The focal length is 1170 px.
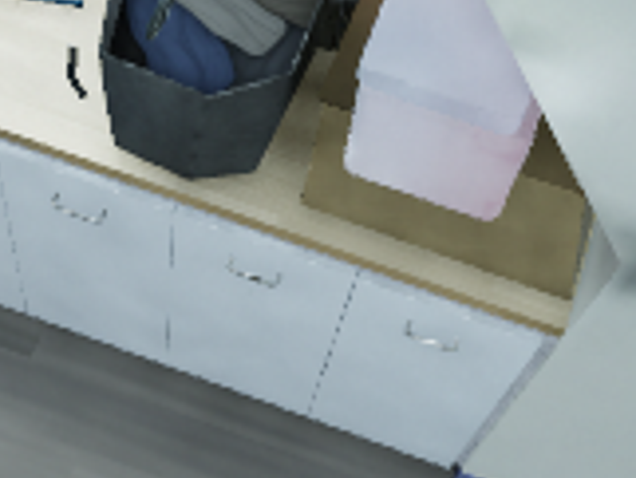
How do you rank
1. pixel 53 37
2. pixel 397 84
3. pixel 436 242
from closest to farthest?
pixel 397 84 < pixel 436 242 < pixel 53 37

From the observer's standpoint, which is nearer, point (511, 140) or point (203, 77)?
point (511, 140)

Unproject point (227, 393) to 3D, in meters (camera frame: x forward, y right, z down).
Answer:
(2.968, -0.233, 0.396)

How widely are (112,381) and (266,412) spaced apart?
40.1cm

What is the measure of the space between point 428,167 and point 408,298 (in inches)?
19.51

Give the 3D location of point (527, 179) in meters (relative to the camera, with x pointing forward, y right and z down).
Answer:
(1.951, 0.344, -0.095)

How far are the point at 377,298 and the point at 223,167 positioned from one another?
1.278 feet

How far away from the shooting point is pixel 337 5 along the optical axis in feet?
7.581

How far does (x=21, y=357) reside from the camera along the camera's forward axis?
2.940 metres

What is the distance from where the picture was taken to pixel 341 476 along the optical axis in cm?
289.9

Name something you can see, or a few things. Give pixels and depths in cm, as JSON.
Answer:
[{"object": "dark grey fabric bin", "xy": [191, 29], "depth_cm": 209.1}, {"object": "pink bin", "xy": [416, 156], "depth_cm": 177.2}]

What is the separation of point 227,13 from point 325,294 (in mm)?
579

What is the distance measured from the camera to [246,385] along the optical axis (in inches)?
111.33

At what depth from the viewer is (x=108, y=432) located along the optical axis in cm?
287.3

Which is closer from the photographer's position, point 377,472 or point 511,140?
point 511,140

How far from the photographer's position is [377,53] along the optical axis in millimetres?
1660

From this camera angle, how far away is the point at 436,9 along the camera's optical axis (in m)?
1.713

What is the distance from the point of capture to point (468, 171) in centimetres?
176.3
